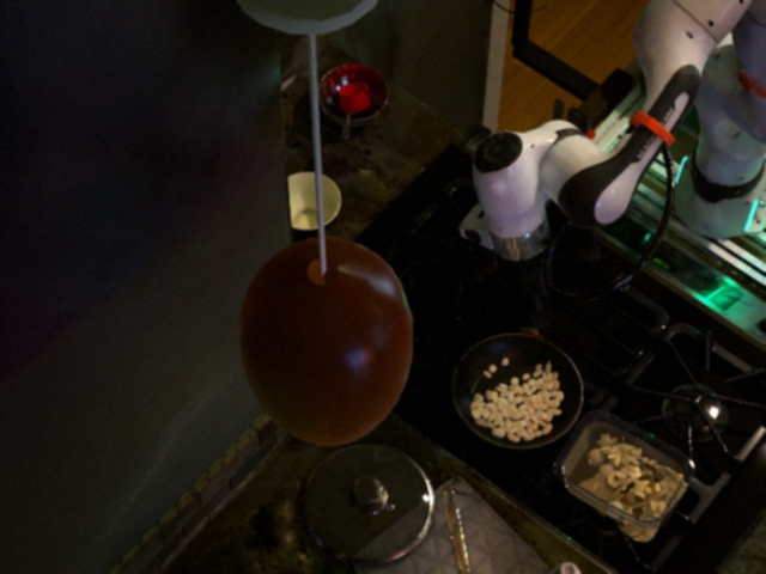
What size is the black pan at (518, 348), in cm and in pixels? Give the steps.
Real size ≈ 19.6 cm
Opposite edges: (466, 425), (568, 356)
Size in the image = √((568 − 466)² + (425 − 356)²) = 123 px
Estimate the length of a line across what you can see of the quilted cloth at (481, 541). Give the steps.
Real size ≈ 7.6 cm
Opposite edges: (466, 557), (503, 521)
Size in the image = √((503 − 466)² + (557 − 521)²) = 52 px
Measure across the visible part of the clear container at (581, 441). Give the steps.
Real size ≈ 18.7 cm
Opposite edges: (567, 440), (679, 502)
Size in the image = √((679 − 567)² + (502 − 440)²) = 128 px
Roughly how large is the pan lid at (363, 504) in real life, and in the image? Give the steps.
Real size ≈ 18.9 cm
Opposite edges: (301, 504), (434, 504)
Size in the image = 434 − 301 = 133 px
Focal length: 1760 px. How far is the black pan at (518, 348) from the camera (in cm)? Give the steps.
Depth = focal length × real size ÷ size in the image = 1760 × 19.6 ÷ 123 = 280.5 cm
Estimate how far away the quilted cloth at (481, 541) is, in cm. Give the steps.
Depth = focal length × real size ÷ size in the image = 1760 × 7.6 ÷ 52 = 257.2 cm
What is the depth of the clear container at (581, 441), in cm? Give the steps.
Depth = focal length × real size ÷ size in the image = 1760 × 18.7 ÷ 128 = 257.1 cm
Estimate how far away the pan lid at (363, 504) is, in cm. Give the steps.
Depth = focal length × real size ÷ size in the image = 1760 × 18.9 ÷ 133 = 250.1 cm
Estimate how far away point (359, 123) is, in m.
3.018
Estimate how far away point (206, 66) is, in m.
1.764
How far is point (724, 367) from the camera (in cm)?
282.7
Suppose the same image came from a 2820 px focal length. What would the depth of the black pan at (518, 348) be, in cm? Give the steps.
Depth = focal length × real size ÷ size in the image = 2820 × 19.6 ÷ 123 = 449.4 cm
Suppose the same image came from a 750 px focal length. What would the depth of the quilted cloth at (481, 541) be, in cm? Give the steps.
Depth = focal length × real size ÷ size in the image = 750 × 7.6 ÷ 52 = 109.6 cm
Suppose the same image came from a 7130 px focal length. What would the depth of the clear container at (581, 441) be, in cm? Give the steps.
Depth = focal length × real size ÷ size in the image = 7130 × 18.7 ÷ 128 = 1041.6 cm
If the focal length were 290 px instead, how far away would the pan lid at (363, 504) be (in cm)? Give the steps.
Depth = focal length × real size ÷ size in the image = 290 × 18.9 ÷ 133 = 41.2 cm
